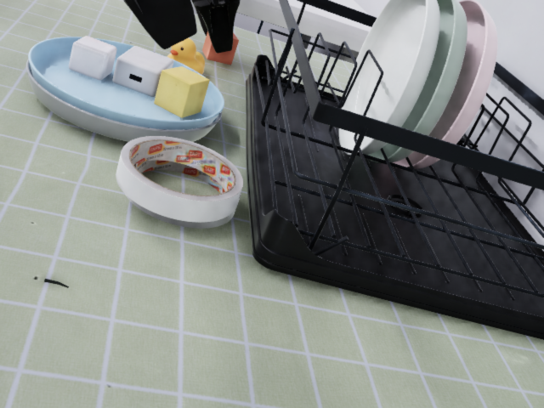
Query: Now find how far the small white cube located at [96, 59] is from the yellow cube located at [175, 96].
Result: ~8.5 centimeters
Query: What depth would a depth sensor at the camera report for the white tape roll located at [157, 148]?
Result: That's 49.1 centimeters.
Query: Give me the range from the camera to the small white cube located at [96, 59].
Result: That's 60.0 centimeters.
